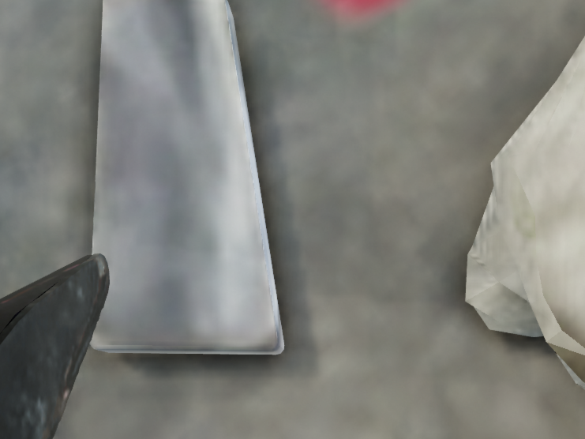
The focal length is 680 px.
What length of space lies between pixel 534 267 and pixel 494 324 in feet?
0.10

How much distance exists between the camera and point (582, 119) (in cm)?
18.1

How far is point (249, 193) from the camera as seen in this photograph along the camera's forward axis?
0.22 meters

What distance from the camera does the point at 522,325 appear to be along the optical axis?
201 mm

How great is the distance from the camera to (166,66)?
0.756 feet

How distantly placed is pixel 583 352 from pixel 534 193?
0.138ft

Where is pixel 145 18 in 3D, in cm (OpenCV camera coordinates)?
(-5.2, -7.0, 23.6)

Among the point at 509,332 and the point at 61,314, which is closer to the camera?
the point at 61,314

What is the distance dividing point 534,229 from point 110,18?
0.16m

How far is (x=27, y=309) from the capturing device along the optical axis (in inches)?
3.78

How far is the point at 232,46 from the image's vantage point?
0.756ft

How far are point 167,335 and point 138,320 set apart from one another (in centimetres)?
1.0

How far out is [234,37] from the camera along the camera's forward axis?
0.768 feet

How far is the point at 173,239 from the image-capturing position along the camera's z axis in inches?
8.41

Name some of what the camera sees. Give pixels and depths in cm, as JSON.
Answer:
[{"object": "tapered grey metal slab", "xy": [176, 58], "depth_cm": 23.1}]

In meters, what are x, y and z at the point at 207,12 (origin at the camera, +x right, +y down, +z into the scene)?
(-0.030, -0.072, 0.234)

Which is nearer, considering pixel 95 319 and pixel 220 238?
pixel 95 319

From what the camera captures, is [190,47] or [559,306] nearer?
[559,306]
